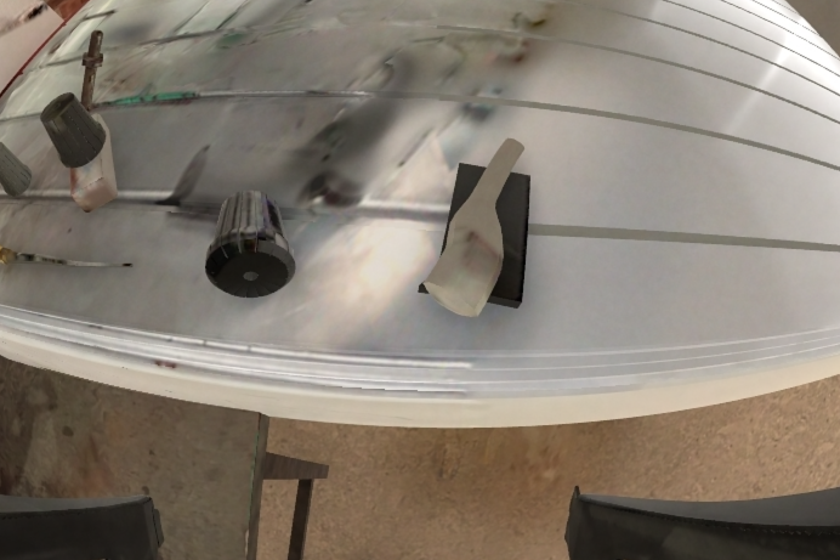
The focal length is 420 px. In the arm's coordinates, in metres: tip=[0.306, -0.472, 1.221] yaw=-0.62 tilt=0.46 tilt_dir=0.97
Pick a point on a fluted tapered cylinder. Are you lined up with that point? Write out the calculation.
Fluted tapered cylinder: at (238, 250)
Spot straight below the gripper: (382, 479)
Gap right in the image: about -0.070 m
Gap up in the image: about 0.120 m
Image right, in the arm's axes = (cos(yaw), sin(yaw)) = (cos(-0.62), sin(-0.62)) = (0.814, -0.581)
Image up, in the arm's axes = (-sin(yaw), cos(yaw)) = (0.581, 0.814)
Move = gap right * image right + gap up * image up = -0.070 * (0.814, -0.581) + 0.120 * (0.581, 0.814) = (0.013, 0.138) m
New position = tip + move = (0.306, -0.472) + (0.013, 0.138) = (0.319, -0.334) m
Distance to move = sqrt(0.013^2 + 0.138^2) = 0.139 m
Lined up (within 0.02 m)? 0.139 >= 0.02, so no
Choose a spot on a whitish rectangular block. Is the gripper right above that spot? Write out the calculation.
Whitish rectangular block: at (85, 190)
Spot straight below the gripper: (382, 479)
Gap right in the image: about -0.222 m
Gap up in the image: about 0.187 m
Image right, in the arm's axes = (cos(yaw), sin(yaw)) = (cos(-0.62), sin(-0.62)) = (0.814, -0.581)
Image up, in the arm's axes = (-sin(yaw), cos(yaw)) = (0.581, 0.814)
Move = gap right * image right + gap up * image up = -0.222 * (0.814, -0.581) + 0.187 * (0.581, 0.814) = (-0.072, 0.281) m
New position = tip + move = (0.306, -0.472) + (-0.072, 0.281) = (0.234, -0.191) m
Distance to move = sqrt((-0.072)^2 + 0.281^2) = 0.290 m
Lined up (within 0.02 m)? 0.290 >= 0.02, so no
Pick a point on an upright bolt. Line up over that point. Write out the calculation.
Upright bolt: at (90, 66)
Spot straight below the gripper: (382, 479)
Gap right in the image: about -0.280 m
Gap up in the image: about 0.327 m
Image right, in the arm's axes = (cos(yaw), sin(yaw)) = (cos(-0.62), sin(-0.62)) = (0.814, -0.581)
Image up, in the arm's axes = (-sin(yaw), cos(yaw)) = (0.581, 0.814)
Move = gap right * image right + gap up * image up = -0.280 * (0.814, -0.581) + 0.327 * (0.581, 0.814) = (-0.038, 0.429) m
New position = tip + move = (0.306, -0.472) + (-0.038, 0.429) = (0.268, -0.043) m
Distance to move = sqrt((-0.038)^2 + 0.429^2) = 0.431 m
Lined up to begin with (within 0.02 m)? 0.431 >= 0.02, so no
